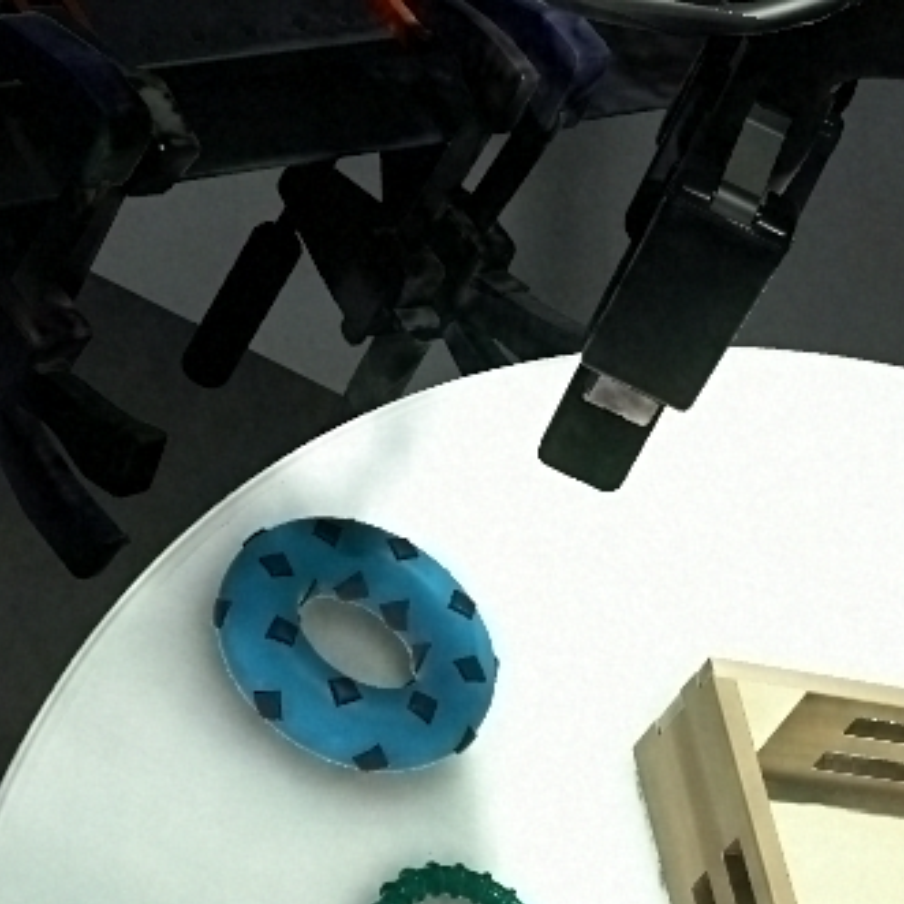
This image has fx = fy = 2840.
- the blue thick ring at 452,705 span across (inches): 4
